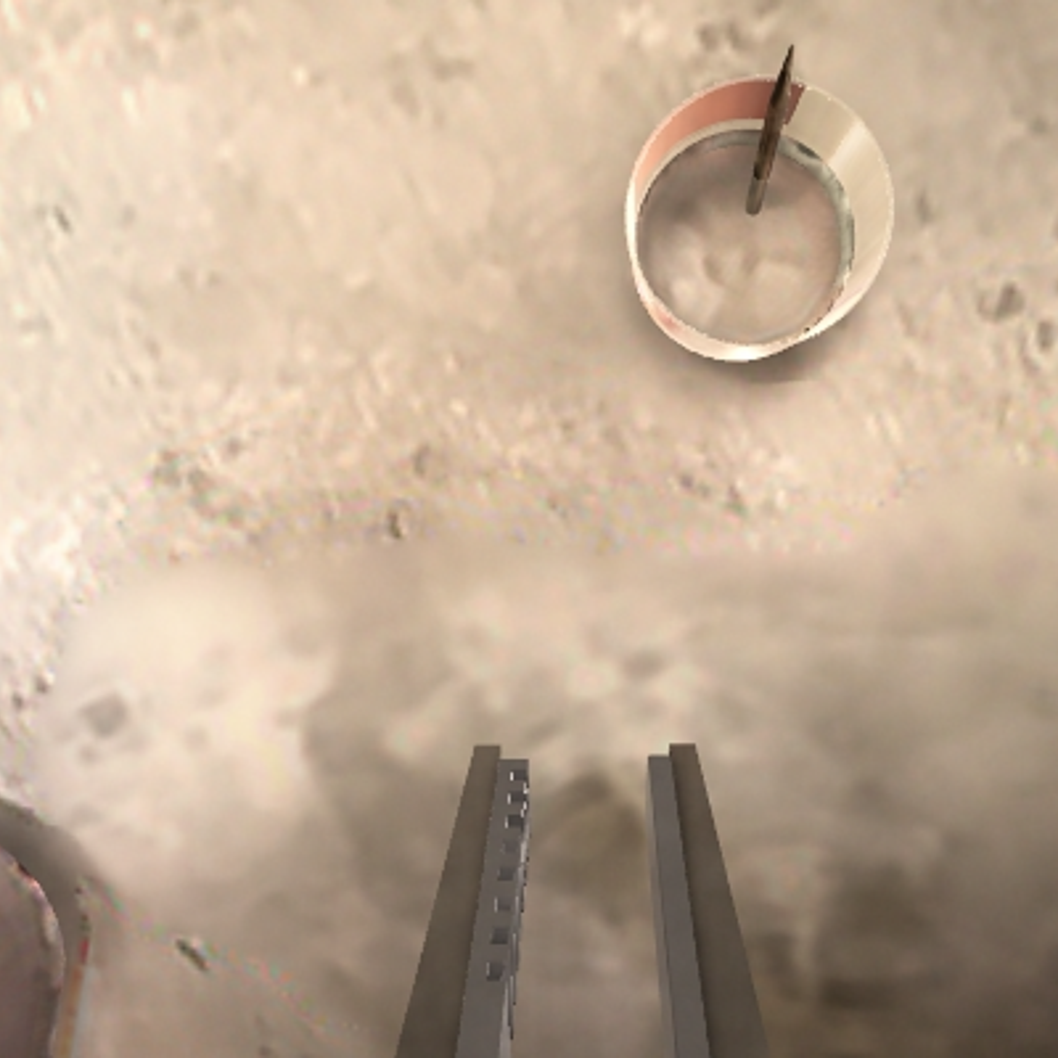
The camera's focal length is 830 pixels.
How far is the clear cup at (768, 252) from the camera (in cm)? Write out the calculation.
Actual size ~ 6.3 cm
Endpoints: (725, 79), (792, 346)
Size in the image = sqrt((792 - 725)**2 + (346 - 79)**2) = 275 px
Depth = focal length * actual size / size in the image = 830 * 6.3 / 275 = 19.0 cm
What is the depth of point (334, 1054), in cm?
27.4
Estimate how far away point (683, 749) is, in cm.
11.1
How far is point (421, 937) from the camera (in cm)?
26.8
